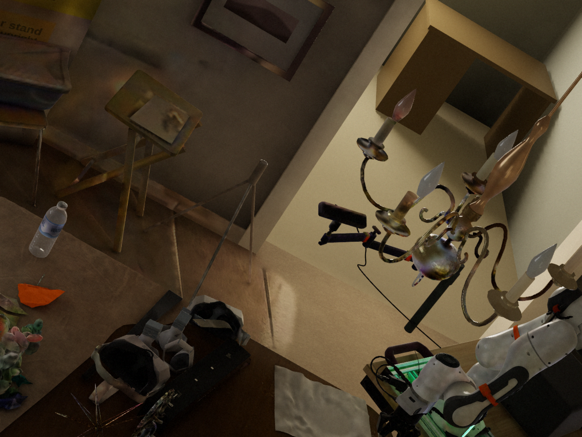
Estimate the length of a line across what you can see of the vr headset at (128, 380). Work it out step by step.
Physical size ≈ 20.0 cm
Endpoints: (100, 345), (145, 401)
Size in pixels = √((145 - 100)² + (401 - 345)²) = 72 px
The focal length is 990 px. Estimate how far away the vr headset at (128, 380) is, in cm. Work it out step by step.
Distance from the camera = focal length × physical size / size in pixels = 990 × 20.0 / 72 = 275.0 cm
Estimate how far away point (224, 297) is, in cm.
466.0
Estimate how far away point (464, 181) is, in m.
2.404
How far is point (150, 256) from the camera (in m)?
4.606
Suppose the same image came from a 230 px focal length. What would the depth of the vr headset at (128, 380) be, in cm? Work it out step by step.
Distance from the camera = focal length × physical size / size in pixels = 230 × 20.0 / 72 = 63.9 cm
